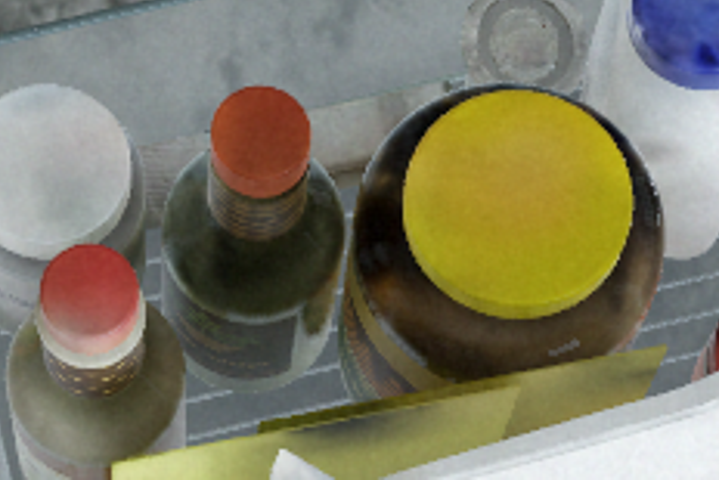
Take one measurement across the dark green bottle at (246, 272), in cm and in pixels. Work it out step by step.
True size ≈ 4.7 cm
Opposite edges: (161, 265), (337, 281)
Size in the image = √((337 − 161)² + (281 − 265)²) = 177 px
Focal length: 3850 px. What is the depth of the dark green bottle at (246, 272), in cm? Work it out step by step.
Depth = focal length × true size / size in the image = 3850 × 4.7 / 177 = 102.2 cm
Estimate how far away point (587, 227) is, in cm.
94.9
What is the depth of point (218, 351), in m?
1.053
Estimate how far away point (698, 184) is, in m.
1.029
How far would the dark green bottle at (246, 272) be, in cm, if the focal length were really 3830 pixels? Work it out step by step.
Depth = focal length × true size / size in the image = 3830 × 4.7 / 177 = 101.7 cm
